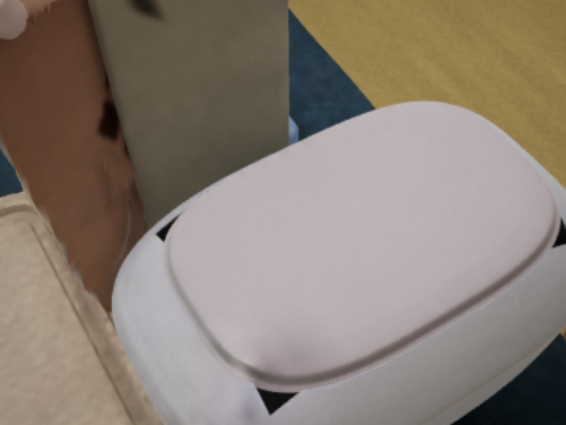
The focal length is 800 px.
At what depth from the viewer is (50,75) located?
24.4 centimetres

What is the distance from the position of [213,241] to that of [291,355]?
4.6 centimetres

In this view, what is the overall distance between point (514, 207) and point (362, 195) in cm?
4.9

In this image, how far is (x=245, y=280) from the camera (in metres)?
0.24

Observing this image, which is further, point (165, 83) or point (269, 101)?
point (269, 101)

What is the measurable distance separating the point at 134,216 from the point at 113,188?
0.083ft

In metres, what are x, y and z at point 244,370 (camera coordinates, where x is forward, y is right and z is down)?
(0.229, -0.011, 0.045)

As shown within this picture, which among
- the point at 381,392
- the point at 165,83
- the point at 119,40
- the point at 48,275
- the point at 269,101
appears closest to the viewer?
the point at 381,392

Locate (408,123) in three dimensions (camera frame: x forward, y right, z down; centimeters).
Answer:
(28.1, 4.4, -3.1)

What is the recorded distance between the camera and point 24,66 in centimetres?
23.5

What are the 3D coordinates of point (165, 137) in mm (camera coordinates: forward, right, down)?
(299, -44, -28)

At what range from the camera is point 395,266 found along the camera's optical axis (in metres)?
0.24

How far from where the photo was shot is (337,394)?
0.750ft

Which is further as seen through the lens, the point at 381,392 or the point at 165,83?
the point at 165,83

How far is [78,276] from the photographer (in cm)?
29.7

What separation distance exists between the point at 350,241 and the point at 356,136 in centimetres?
4.5

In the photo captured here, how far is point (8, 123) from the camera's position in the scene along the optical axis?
9.48 inches

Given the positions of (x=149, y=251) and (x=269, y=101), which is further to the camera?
(x=269, y=101)

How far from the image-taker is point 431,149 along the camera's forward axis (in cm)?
27.3

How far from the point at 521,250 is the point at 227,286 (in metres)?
0.09

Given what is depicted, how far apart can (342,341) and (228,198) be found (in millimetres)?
63

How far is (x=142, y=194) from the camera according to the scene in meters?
0.32

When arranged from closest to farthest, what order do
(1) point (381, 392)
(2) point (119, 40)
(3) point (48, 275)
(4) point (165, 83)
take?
1. (1) point (381, 392)
2. (2) point (119, 40)
3. (4) point (165, 83)
4. (3) point (48, 275)
